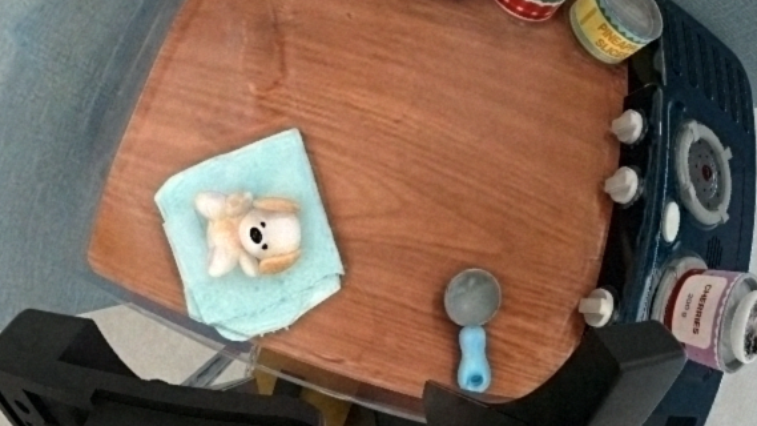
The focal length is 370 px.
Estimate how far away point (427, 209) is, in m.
0.24
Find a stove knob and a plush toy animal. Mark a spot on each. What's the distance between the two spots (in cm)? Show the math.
Stove knob: pixel (633, 121), depth ≈ 20.5 cm
Plush toy animal: pixel (273, 220), depth ≈ 21.0 cm
Gap across the image ≈ 26.4 cm
Depth gap = 21.0 - 20.5 = 0.5 cm
Total distance = √(gap across the image² + depth gap²) = √(26.4² + 0.5²) = 26.4 cm
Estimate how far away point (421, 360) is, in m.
0.24
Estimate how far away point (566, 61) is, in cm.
23.7
